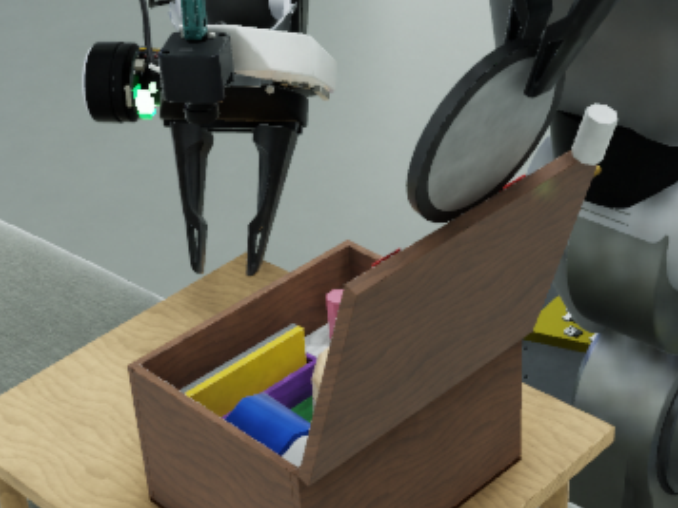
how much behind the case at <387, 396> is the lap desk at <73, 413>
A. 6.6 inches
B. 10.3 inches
A
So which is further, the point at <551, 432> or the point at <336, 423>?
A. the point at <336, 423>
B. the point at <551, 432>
B
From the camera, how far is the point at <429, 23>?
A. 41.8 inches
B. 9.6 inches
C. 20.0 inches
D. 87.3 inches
D
